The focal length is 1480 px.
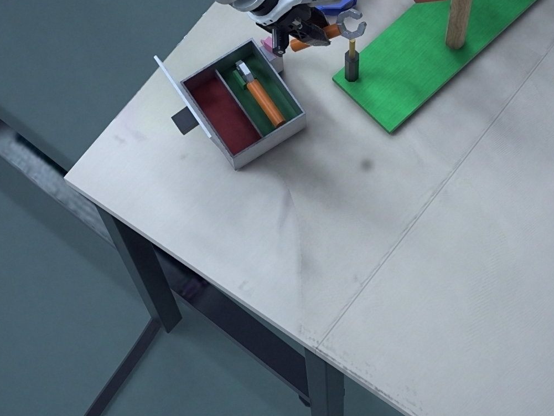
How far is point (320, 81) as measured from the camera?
6.308 feet

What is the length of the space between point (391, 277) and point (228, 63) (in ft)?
1.15

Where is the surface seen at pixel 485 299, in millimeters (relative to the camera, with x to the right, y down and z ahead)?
(257, 113, 1822)

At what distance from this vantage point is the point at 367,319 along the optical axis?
1.82m

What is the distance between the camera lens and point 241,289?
1.84 meters

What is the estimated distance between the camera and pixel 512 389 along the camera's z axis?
1.79 m

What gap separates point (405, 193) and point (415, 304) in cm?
14.6

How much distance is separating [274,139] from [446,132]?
223 millimetres

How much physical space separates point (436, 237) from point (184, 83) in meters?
0.38

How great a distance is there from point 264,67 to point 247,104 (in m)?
0.06

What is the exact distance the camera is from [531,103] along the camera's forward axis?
74.83 inches

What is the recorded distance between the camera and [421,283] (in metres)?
1.83

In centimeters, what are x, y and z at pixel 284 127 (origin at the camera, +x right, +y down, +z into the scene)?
(0.9, -10.2, 185.6)

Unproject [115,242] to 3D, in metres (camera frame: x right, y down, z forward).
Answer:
(-0.239, 0.052, 2.184)

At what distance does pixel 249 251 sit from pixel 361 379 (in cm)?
21.4

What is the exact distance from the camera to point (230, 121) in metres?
1.90

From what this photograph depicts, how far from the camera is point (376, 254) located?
6.057 ft

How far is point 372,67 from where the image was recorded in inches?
75.36
